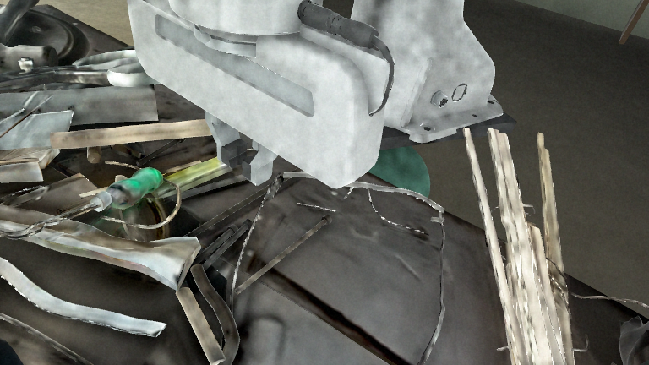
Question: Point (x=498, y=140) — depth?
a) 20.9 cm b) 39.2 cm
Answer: b)

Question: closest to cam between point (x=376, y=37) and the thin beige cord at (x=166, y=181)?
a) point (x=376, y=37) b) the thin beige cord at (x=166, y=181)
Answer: a)

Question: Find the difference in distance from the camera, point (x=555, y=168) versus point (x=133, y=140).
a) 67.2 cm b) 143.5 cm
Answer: b)

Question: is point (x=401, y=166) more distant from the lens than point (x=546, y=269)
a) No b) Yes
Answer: b)

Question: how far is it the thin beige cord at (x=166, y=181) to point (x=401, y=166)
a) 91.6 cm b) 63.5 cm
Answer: b)

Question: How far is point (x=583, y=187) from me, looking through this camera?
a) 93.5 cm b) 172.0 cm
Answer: b)

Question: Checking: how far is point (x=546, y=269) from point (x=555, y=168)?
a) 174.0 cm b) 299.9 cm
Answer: a)

